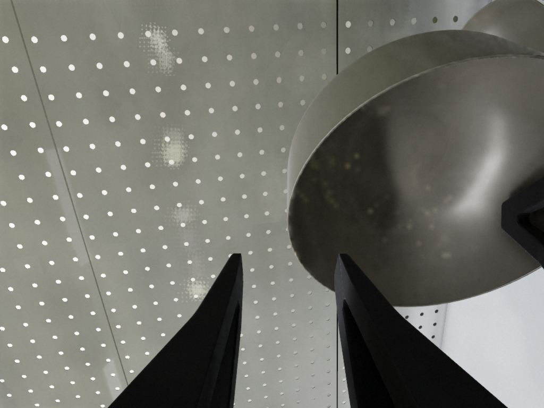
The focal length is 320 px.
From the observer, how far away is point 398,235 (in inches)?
7.84

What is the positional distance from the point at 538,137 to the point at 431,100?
0.05m

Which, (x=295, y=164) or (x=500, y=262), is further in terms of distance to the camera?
(x=500, y=262)

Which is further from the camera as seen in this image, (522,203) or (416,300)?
(416,300)

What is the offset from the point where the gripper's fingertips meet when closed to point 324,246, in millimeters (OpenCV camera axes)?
(24, 2, 67)

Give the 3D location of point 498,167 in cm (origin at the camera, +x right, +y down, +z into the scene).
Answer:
(12.0, -1.9, 17.1)

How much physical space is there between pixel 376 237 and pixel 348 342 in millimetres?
110

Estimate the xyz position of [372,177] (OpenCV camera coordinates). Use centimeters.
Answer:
(5.9, -1.5, 18.9)

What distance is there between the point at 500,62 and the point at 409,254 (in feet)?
0.36

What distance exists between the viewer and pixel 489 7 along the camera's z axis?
28.6cm

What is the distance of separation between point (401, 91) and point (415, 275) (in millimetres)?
103

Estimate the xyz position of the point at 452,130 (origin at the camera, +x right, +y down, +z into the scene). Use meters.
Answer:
(0.095, -0.038, 0.169)

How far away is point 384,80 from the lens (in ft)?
0.34

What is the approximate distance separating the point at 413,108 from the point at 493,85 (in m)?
0.03

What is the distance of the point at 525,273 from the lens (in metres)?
0.16

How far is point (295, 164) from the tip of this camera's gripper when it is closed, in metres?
0.04

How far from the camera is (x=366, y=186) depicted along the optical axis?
0.19m

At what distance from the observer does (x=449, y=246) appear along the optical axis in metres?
0.19

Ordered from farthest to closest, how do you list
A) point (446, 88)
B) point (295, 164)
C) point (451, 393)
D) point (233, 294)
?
point (446, 88), point (295, 164), point (233, 294), point (451, 393)

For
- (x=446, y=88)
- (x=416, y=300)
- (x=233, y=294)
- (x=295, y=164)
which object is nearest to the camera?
(x=233, y=294)

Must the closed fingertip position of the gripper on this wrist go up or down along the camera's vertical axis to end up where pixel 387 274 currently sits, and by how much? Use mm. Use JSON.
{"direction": "down", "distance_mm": 20}

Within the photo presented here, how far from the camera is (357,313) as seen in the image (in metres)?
0.09

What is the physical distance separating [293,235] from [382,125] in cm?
7.5

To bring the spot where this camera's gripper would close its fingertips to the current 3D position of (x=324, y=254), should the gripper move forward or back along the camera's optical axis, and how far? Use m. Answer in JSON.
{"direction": "forward", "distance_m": 0.064}

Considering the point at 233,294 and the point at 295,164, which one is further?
the point at 295,164

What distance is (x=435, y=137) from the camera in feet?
0.56

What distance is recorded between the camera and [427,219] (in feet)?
0.64
